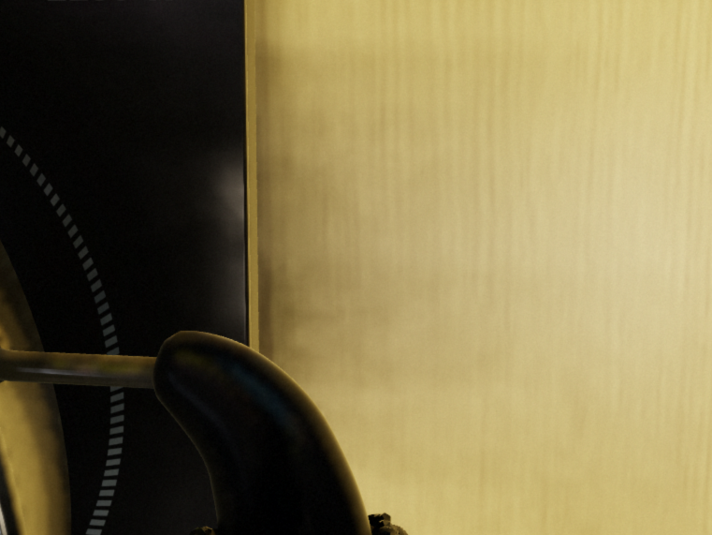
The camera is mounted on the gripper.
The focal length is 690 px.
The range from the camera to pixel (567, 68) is 22.0 cm.
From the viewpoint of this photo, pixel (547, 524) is 24.1 cm away.
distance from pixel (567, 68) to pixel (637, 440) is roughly 12.7 cm
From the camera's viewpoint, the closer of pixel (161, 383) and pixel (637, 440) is pixel (161, 383).
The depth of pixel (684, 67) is 21.8 cm.
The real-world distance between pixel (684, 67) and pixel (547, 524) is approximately 15.9 cm.
